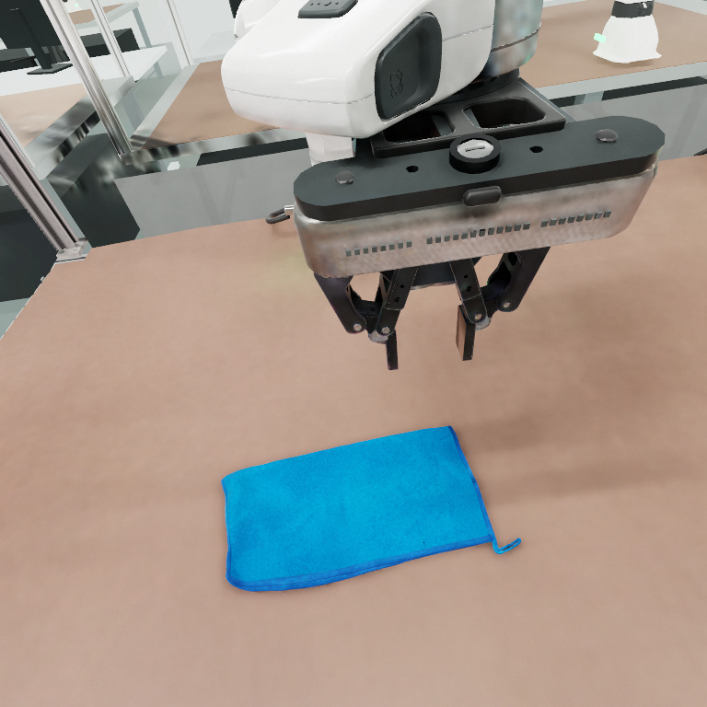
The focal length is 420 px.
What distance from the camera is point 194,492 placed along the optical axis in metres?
0.53

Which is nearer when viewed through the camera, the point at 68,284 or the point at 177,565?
the point at 177,565

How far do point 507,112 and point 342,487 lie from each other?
0.43m

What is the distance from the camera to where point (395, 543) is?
0.46 metres

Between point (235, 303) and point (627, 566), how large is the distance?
2.236 ft

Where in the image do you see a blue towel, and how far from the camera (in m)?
(284, 537), 0.473 m

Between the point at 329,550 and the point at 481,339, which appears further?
the point at 481,339

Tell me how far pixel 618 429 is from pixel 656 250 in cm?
40.9

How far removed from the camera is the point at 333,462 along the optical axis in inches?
20.75

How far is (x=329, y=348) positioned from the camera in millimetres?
673

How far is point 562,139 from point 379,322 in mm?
153

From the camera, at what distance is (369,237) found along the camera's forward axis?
0.14 meters

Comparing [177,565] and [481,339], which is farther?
[481,339]

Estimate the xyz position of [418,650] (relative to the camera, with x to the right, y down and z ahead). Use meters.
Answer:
(0.060, 0.276, 0.392)

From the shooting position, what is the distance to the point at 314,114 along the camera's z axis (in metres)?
0.13

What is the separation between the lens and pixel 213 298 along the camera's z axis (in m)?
0.80

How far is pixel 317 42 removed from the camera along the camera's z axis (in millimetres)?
127

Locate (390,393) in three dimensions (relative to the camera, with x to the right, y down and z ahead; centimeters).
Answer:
(5.3, 5.7, 59.8)
